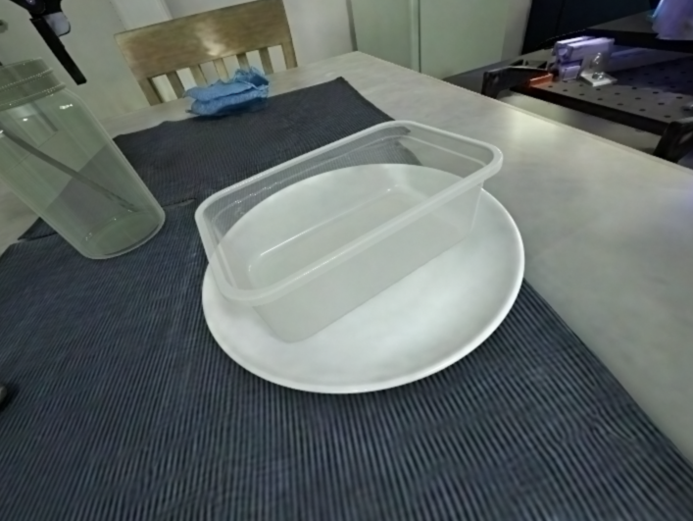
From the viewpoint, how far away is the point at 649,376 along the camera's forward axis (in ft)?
0.417

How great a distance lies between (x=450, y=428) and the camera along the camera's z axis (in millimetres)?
124

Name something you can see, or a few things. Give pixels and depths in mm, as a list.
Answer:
- wooden chair (247,23): 798 mm
- blue cloth (249,99): 495 mm
- clear plastic container (388,178): 230 mm
- clear glass jar (51,148): 209 mm

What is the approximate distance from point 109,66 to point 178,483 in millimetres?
2105

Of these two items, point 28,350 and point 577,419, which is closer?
point 577,419

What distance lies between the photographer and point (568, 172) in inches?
9.70

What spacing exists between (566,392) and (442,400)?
0.054m

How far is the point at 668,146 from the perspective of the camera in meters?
0.242

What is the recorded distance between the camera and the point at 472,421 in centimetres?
12.5

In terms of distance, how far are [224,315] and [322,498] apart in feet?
0.335

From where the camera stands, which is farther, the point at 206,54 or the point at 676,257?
the point at 206,54

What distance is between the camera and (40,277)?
10.49 inches

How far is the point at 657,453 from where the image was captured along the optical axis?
105 mm

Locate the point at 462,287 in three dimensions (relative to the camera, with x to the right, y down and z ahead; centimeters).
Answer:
(6.5, 1.6, 16.2)

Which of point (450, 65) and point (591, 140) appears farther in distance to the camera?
point (450, 65)

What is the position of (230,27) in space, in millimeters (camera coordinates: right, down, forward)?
(-302, -608, 797)

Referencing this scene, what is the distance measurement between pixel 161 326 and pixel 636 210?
0.335 m

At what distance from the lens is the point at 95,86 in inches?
62.09
